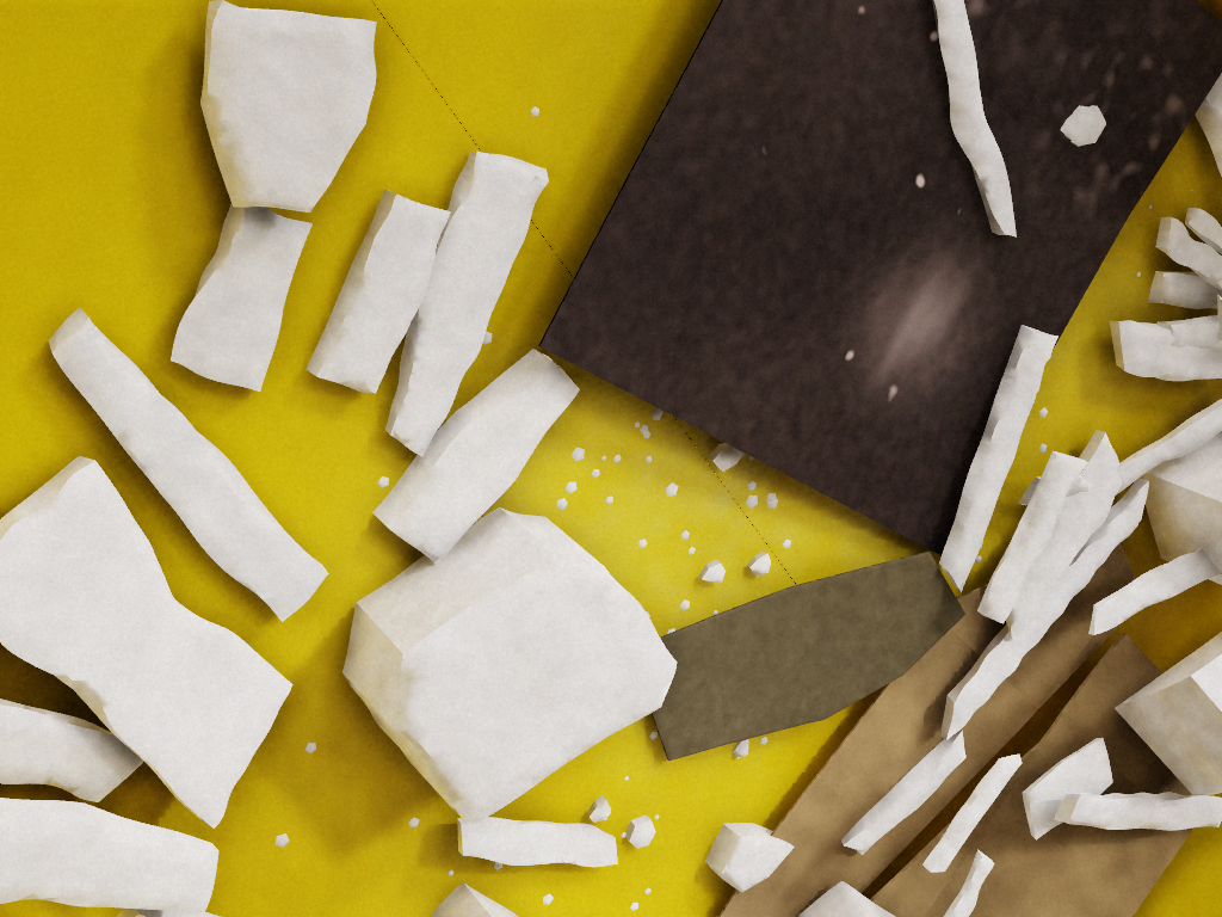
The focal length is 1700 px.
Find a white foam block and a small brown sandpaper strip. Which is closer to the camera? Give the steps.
White foam block: pixel (550, 674), depth ≈ 24.1 cm
Small brown sandpaper strip: pixel (901, 608), depth ≈ 29.4 cm
Compare the depths: 24.1 < 29.4
Closer to the camera: white foam block
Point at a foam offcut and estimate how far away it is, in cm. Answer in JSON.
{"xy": [147, 675], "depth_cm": 22.4}
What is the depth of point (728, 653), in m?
0.281
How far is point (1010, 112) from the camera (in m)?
0.274
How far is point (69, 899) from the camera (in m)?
0.214
